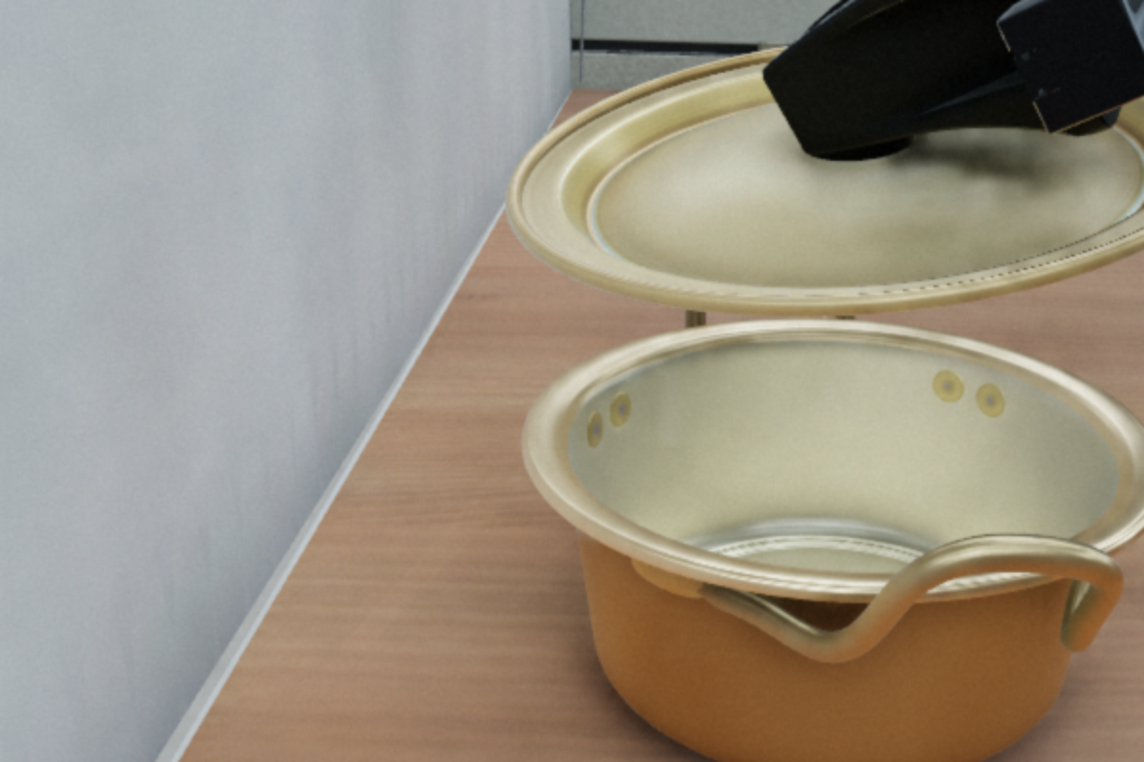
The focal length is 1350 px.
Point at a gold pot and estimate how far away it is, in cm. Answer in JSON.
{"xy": [858, 485], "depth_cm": 44.0}
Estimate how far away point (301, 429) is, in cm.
43.8
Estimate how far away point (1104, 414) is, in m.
0.372
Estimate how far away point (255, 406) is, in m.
0.395
